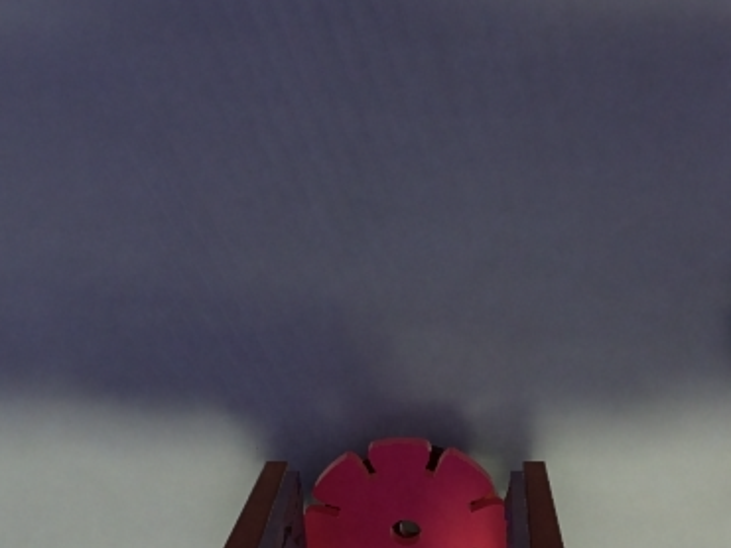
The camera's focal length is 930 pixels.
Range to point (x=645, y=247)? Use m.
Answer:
0.147
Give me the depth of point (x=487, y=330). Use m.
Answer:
0.155
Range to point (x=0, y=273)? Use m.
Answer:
0.160
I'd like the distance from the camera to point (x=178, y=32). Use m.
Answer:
0.143
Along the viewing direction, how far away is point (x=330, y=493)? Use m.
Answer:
0.147
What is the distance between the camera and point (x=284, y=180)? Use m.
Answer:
0.149
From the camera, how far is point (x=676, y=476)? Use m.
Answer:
0.161
